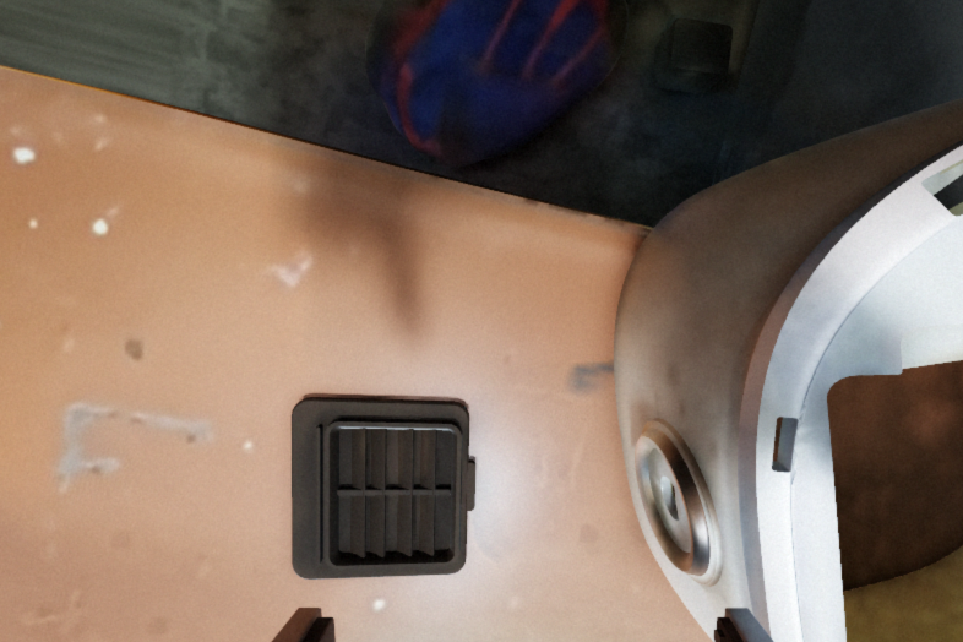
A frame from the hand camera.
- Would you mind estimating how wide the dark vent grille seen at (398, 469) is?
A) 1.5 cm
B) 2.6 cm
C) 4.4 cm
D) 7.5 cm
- D)
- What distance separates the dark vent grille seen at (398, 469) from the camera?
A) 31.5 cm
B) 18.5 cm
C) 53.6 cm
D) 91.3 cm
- B)
